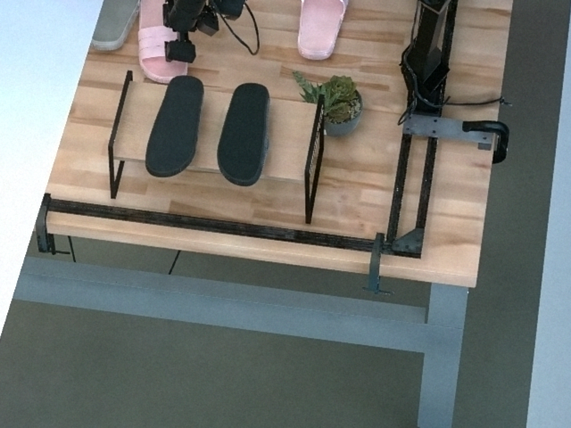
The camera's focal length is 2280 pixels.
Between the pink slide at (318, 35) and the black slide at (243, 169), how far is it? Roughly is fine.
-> 2 ft.
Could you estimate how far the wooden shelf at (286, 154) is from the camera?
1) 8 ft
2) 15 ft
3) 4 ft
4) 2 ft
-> 2)
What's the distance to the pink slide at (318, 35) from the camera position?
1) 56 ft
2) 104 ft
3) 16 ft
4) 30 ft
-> 3)
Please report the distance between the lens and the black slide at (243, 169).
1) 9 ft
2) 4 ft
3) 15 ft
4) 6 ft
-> 3)
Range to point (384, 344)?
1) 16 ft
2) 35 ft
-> 1)
